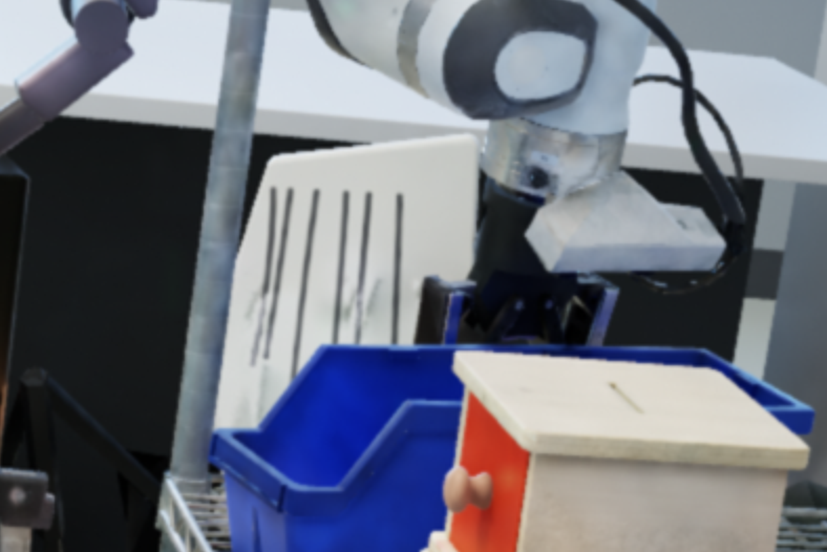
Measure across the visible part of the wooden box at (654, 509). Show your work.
Actual span ≈ 17.0 cm
Edge pixels: (442, 494), (780, 519)
Span in pixels = √((780 − 442)² + (519 − 494)²) = 339 px
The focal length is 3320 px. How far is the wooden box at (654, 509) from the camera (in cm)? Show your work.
Depth = focal length × actual span / span in pixels = 3320 × 17.0 / 339 = 166.5 cm
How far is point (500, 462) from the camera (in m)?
1.682
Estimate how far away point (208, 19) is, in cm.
411.4
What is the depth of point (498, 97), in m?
2.031
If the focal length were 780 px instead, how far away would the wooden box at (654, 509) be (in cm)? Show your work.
Depth = focal length × actual span / span in pixels = 780 × 17.0 / 339 = 39.1 cm
